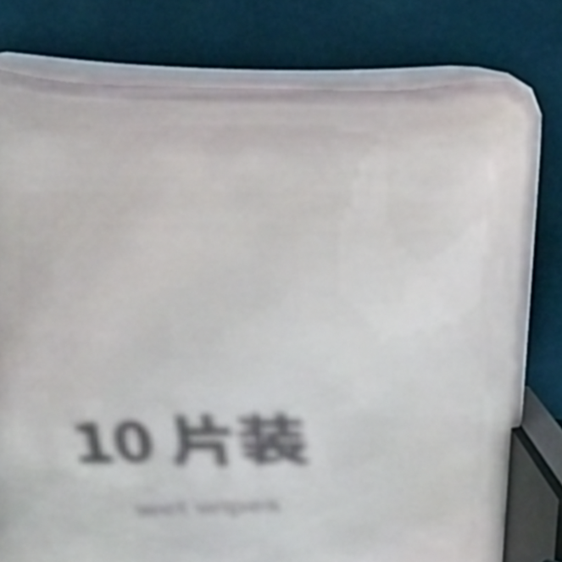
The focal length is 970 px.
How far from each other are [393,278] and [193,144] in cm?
3.1

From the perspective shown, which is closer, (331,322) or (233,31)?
(331,322)

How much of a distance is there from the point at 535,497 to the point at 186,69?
0.07m

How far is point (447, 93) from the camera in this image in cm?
12.2

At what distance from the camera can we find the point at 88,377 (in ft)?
0.42

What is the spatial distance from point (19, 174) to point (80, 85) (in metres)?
0.01

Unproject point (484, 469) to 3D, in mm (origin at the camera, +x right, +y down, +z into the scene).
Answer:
(27, 25, 136)

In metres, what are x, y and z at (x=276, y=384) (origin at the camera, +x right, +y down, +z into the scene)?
(-0.001, 0.014, 0.131)

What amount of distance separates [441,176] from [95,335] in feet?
0.16

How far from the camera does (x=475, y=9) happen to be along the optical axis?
0.15 meters

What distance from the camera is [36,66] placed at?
0.12 metres

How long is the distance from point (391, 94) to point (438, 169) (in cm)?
1.1

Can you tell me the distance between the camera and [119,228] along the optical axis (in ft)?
0.41

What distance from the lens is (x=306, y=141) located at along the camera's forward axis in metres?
0.12

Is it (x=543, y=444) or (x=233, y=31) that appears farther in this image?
(x=233, y=31)

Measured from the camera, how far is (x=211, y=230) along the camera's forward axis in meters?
0.12

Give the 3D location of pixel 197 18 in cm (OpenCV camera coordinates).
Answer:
(-1.3, -4.1, 15.0)

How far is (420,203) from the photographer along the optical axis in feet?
0.41

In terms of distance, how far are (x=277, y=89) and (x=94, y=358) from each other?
1.68 inches

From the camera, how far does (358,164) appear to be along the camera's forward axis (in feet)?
0.41
